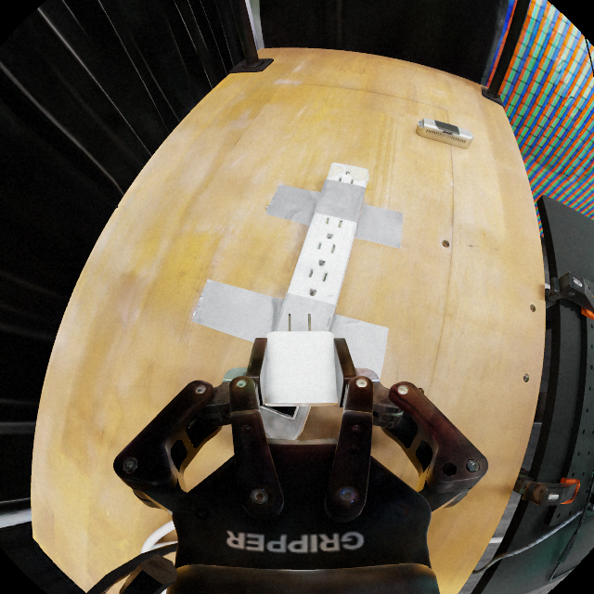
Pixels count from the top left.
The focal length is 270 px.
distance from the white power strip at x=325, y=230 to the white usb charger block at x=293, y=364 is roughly 6 inches
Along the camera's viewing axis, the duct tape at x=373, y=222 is 11 inches out.
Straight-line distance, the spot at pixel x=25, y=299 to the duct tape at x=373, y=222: 18 inches.
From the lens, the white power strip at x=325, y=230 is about 10 inches away.
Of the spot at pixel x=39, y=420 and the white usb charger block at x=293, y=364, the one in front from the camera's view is the white usb charger block at x=293, y=364.
